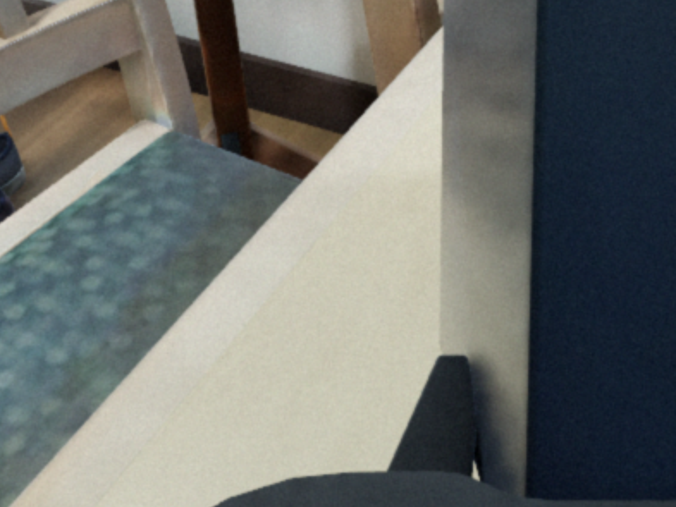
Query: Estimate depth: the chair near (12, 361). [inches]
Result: I'd say 27.3 inches.
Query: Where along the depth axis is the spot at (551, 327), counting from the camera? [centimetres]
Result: That's 8.9 centimetres.
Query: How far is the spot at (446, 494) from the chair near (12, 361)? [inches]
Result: Roughly 27.2 inches.
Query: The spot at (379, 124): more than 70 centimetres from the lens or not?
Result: no
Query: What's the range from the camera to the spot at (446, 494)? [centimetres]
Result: Close to 3.7 centimetres.
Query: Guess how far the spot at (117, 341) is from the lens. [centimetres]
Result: Maybe 69.8 centimetres.
